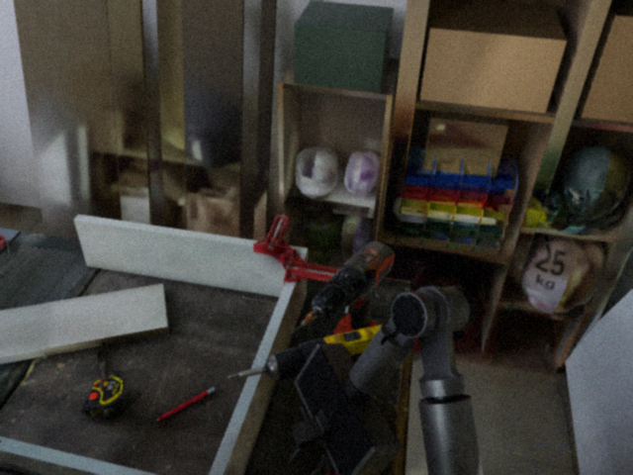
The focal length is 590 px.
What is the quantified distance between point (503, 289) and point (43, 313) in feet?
4.660

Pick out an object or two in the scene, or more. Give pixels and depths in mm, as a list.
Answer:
- white board (95, 328): 1094 mm
- red corner clamp (293, 260): 1094 mm

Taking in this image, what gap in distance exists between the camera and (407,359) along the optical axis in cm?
110.5

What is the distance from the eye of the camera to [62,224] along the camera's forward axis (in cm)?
246.5

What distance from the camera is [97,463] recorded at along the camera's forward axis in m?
0.773

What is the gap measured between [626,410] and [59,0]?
2279 mm

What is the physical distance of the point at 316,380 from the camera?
29.85 inches

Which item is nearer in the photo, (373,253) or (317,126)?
(373,253)

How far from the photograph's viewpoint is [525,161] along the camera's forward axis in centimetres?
194.8

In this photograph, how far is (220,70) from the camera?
2.031 m

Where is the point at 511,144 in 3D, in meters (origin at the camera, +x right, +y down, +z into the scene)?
(0.673, -0.318, 2.024)

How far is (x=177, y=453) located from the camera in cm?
92.3

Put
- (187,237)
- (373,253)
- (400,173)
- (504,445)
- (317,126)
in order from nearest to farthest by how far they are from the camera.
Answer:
1. (373,253)
2. (187,237)
3. (400,173)
4. (504,445)
5. (317,126)

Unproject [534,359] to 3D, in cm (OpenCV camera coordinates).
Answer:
(82.8, 46.3, 223.1)

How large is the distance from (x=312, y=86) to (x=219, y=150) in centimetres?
47.4

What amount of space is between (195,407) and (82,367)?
227mm

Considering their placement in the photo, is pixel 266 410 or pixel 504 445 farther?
pixel 504 445

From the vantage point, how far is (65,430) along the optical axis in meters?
0.949
